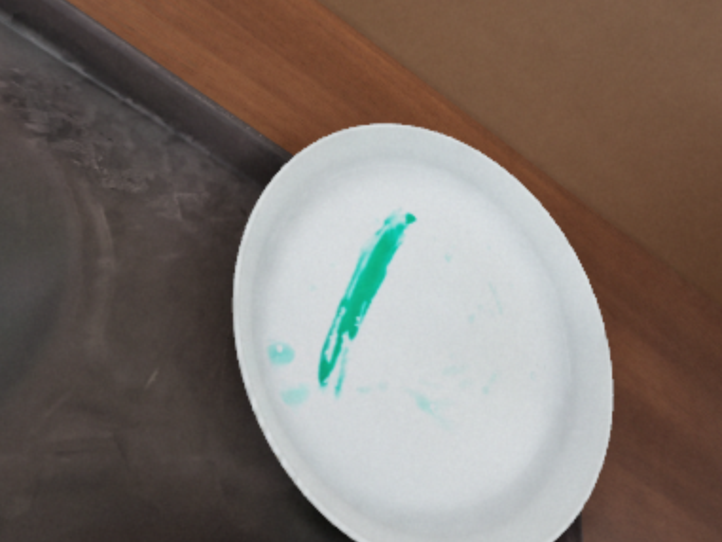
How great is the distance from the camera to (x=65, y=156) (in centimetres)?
15.7

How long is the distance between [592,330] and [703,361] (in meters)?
0.236

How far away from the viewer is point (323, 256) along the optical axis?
0.173 m

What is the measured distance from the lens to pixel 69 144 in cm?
15.9

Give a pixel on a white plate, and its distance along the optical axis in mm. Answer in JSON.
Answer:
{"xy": [429, 398], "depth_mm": 170}

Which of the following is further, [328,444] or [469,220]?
[469,220]

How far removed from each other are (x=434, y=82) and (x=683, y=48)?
18.4 cm

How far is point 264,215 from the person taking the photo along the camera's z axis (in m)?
0.153

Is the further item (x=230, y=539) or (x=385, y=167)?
(x=385, y=167)

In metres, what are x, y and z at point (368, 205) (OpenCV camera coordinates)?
(0.004, -0.032, 0.193)

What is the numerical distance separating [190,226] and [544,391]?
0.595 feet

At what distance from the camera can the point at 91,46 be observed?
0.174 meters

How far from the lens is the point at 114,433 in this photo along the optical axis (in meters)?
0.125

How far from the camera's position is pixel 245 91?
22.5 cm

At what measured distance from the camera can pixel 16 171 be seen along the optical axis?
0.146m

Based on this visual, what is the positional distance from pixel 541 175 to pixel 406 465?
0.308m

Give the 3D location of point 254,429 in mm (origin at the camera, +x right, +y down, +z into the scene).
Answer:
(-36, 54, 144)
